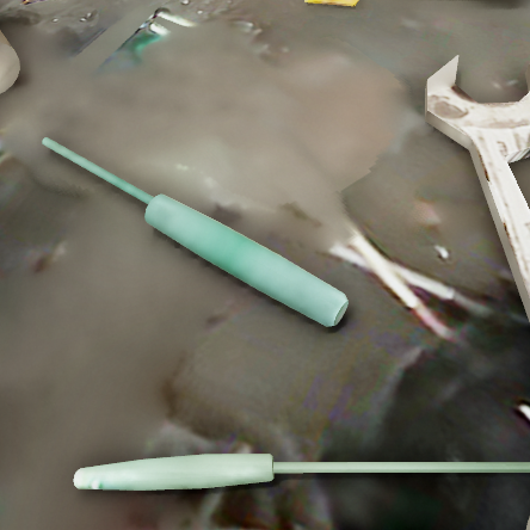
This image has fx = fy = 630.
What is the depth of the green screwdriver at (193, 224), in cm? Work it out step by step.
Physical size: about 1.5 cm
Edges: (182, 245), (201, 212)
Size in pixels = sqrt((201 - 182)^2 + (245 - 212)^2) = 38 px
Depth = focal length * physical size / size in pixels = 630 * 1.5 / 38 = 24.9 cm
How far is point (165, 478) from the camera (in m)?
0.201
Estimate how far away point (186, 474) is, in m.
0.200
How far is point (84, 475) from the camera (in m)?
0.206
